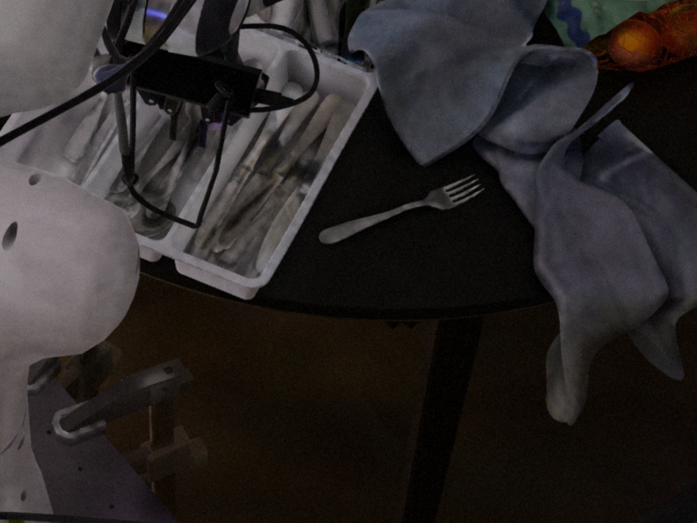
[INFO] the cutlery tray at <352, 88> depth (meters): 2.4
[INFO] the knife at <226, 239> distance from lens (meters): 2.3
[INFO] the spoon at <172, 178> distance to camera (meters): 2.3
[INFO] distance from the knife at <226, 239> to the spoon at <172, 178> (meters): 0.1
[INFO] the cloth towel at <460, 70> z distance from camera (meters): 2.4
